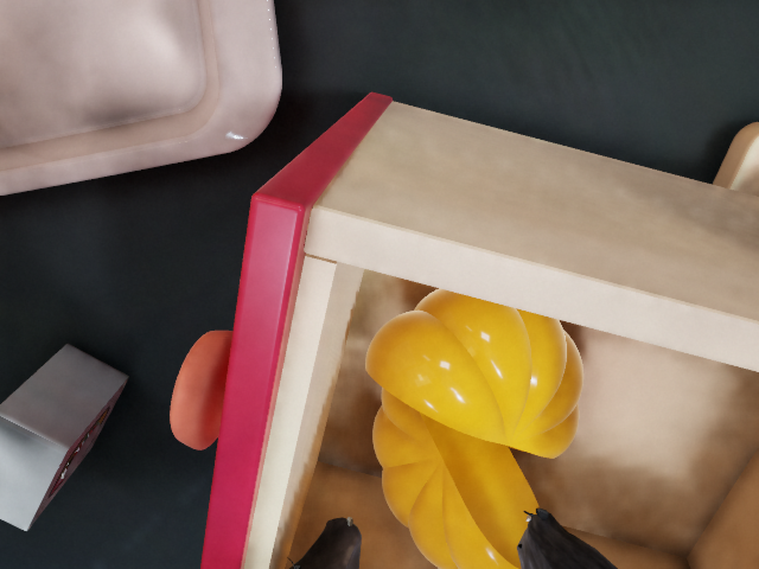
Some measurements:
TCP approach offset of the white rectangular block: 4.7 cm
point 139,327 lateral offset from jaws: left by 8.5 cm
lens-to-point 139,327 distance: 18.3 cm
wrist-cam TCP alignment to point 542,426: right by 2.4 cm, up by 0.4 cm
end effector to point 11,365 axial: 7.9 cm
the white rectangular block lateral offset from jaws: left by 9.9 cm
fingertip approach distance point 542,426: 2.1 cm
point 11,365 left/right of gripper: left
